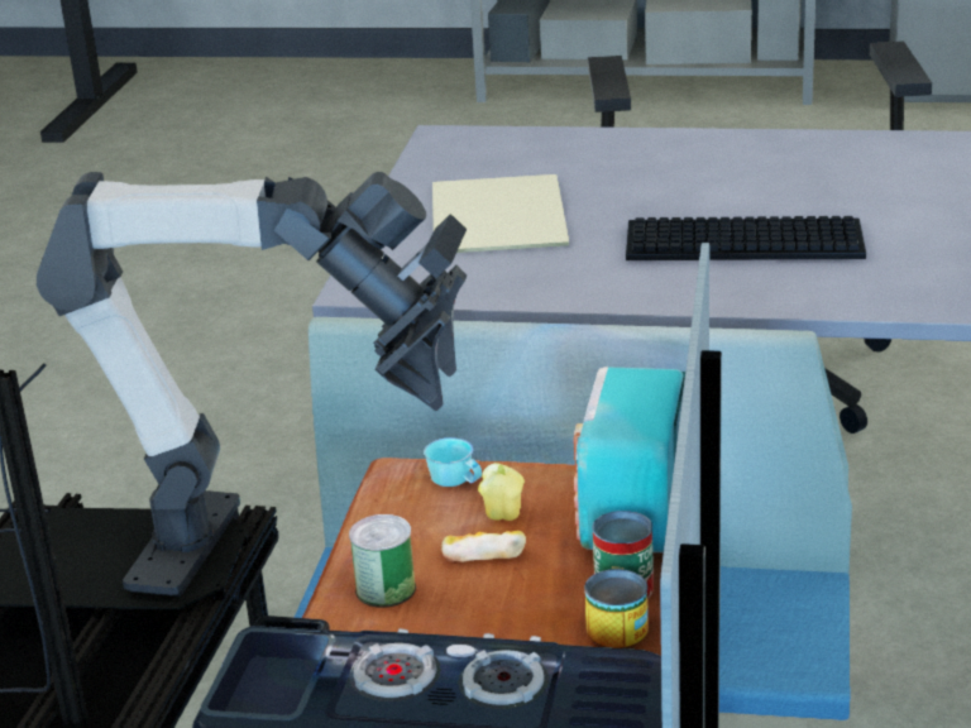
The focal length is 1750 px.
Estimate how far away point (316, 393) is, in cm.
233.4
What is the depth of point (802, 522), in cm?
229.3
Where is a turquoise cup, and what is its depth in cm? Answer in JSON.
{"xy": [455, 469], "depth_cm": 215.3}
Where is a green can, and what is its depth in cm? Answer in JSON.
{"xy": [386, 560], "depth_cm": 192.7}
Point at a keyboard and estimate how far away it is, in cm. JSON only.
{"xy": [727, 239], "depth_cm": 266.4}
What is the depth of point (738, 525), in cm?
230.9
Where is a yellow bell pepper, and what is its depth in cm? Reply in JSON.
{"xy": [498, 497], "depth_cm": 208.0}
